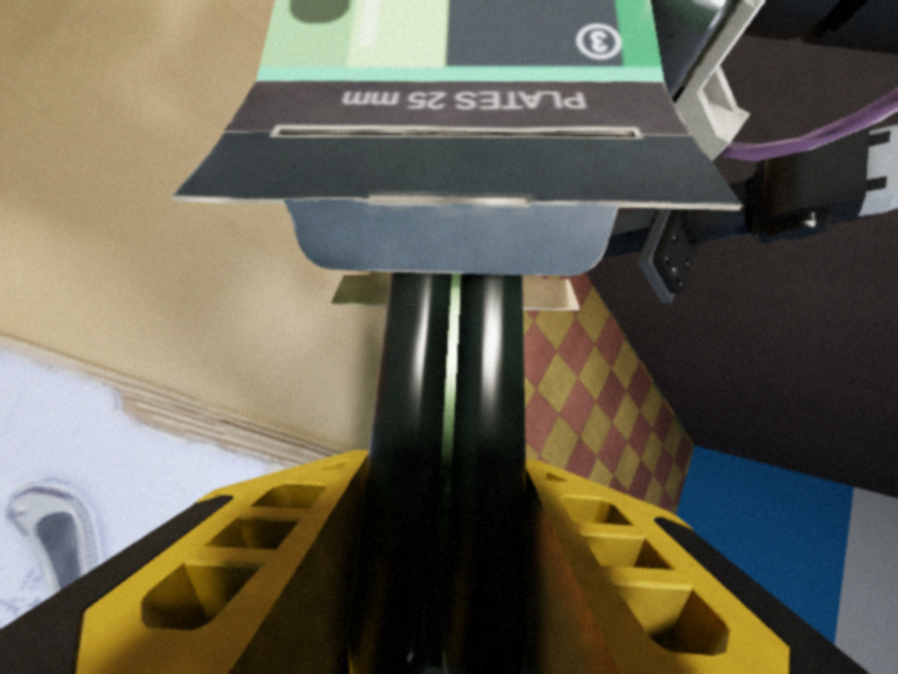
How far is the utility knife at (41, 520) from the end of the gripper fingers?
14.1 inches
